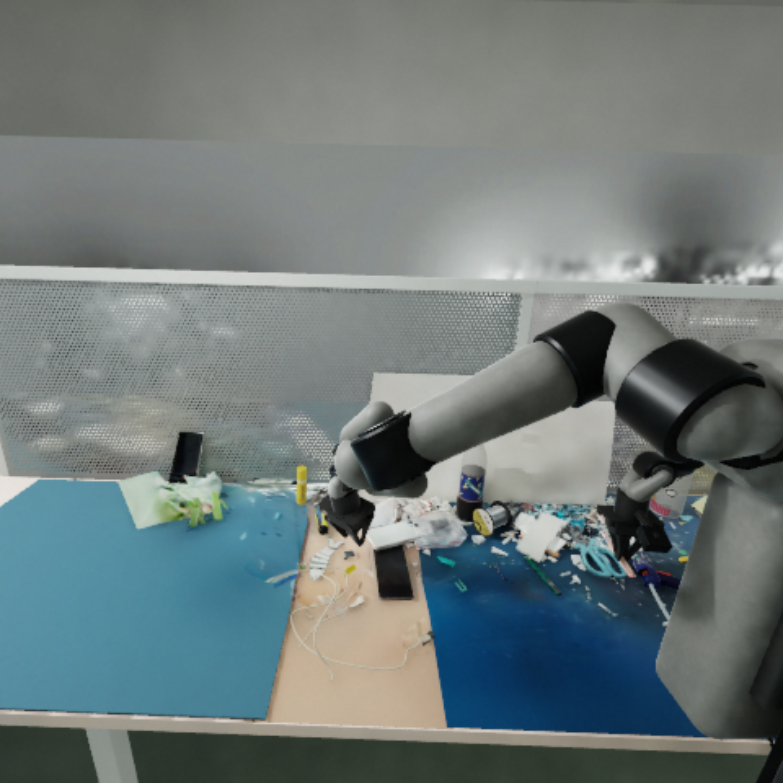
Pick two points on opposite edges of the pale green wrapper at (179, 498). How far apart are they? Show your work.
Actual size ≈ 22.9 cm
Edge pixels: (125, 500), (218, 497)
Size in the image = sqrt((218 - 125)^2 + (500 - 497)^2) = 93 px
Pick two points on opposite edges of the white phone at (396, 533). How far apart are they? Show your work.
Actual size ≈ 13.0 cm
Edge pixels: (368, 541), (420, 528)
Size in the image = sqrt((420 - 368)^2 + (541 - 528)^2) = 54 px
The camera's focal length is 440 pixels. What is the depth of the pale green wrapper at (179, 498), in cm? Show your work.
Distance from the camera = focal length * actual size / size in the image = 440 * 22.9 / 93 = 108.3 cm
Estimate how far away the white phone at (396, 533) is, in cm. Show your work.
Distance from the camera = focal length * actual size / size in the image = 440 * 13.0 / 54 = 105.9 cm
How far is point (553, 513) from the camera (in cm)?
115.4
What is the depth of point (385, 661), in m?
0.734
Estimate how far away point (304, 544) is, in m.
1.012
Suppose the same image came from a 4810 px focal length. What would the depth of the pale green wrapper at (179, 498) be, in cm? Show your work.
Distance from the camera = focal length * actual size / size in the image = 4810 * 22.9 / 93 = 1184.4 cm
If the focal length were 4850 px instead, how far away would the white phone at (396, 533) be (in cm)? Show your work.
Distance from the camera = focal length * actual size / size in the image = 4850 * 13.0 / 54 = 1167.6 cm
